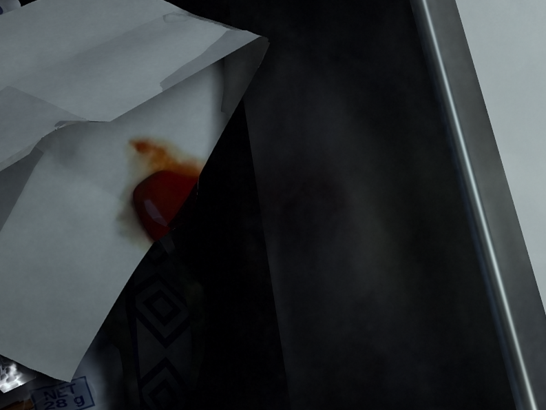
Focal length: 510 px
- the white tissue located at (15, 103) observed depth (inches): 6
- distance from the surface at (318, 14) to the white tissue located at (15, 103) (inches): 4
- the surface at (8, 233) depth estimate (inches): 7
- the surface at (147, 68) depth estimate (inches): 6
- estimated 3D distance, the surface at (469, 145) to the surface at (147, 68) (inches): 4
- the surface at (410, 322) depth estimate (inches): 5
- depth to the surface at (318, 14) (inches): 6
